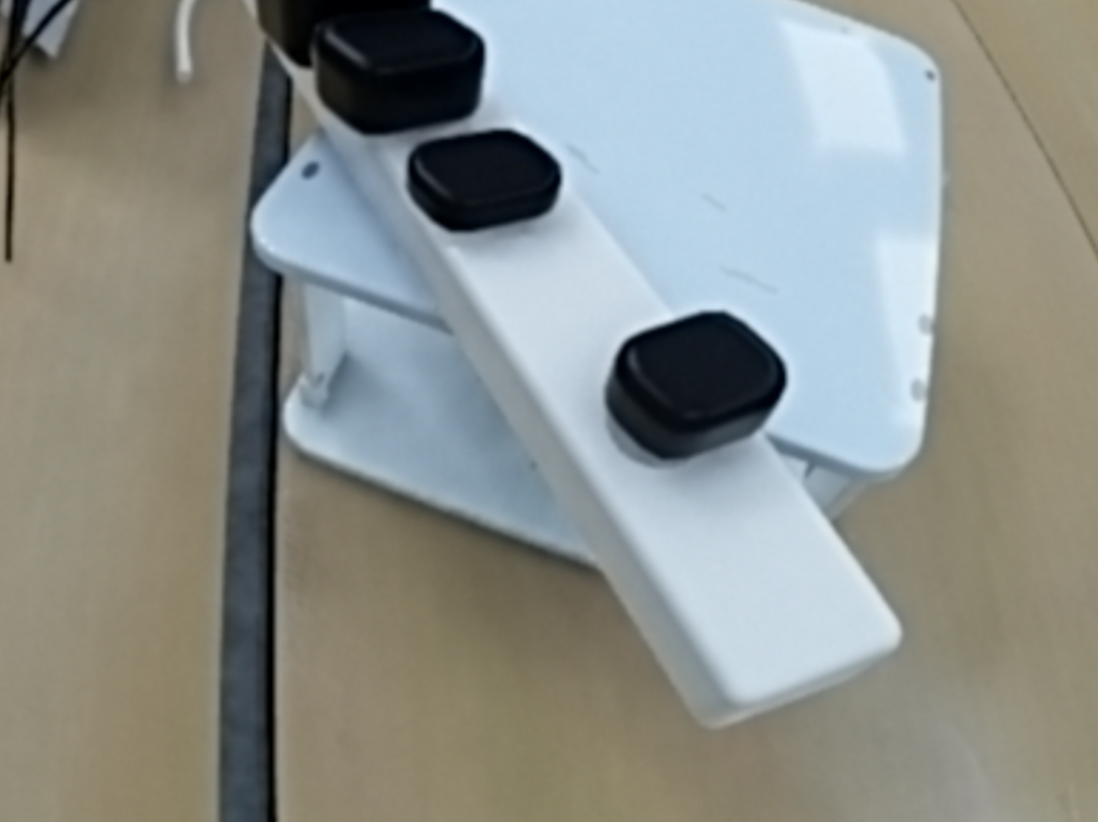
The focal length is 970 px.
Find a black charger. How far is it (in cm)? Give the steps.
Location: (374, 98)
Endpoints: (313, 78), (485, 65)
Span in the image = √((485 − 313)² + (78 − 65)²) = 172 px
Actual span ≈ 5.6 cm
Distance from the camera = focal length × actual span ÷ span in the image = 970 × 5.6 ÷ 172 = 31.6 cm
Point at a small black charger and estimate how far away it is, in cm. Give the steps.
Location: (669, 371)
Endpoints: (608, 413), (782, 356)
Span in the image = √((782 − 608)² + (413 − 356)²) = 183 px
Actual span ≈ 4.8 cm
Distance from the camera = focal length × actual span ÷ span in the image = 970 × 4.8 ÷ 183 = 25.4 cm
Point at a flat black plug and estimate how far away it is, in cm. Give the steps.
Location: (484, 169)
Endpoints: (406, 193), (563, 167)
Span in the image = √((563 − 406)² + (193 − 167)²) = 159 px
Actual span ≈ 4.8 cm
Distance from the camera = focal length × actual span ÷ span in the image = 970 × 4.8 ÷ 159 = 29.3 cm
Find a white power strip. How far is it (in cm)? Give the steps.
Location: (536, 339)
Endpoints: (498, 406), (662, 303)
Span in the image = √((662 − 498)² + (406 − 303)²) = 194 px
Actual span ≈ 5.8 cm
Distance from the camera = focal length × actual span ÷ span in the image = 970 × 5.8 ÷ 194 = 29.0 cm
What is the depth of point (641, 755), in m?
0.380
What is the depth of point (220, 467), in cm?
44.7
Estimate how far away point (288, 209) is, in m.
0.338
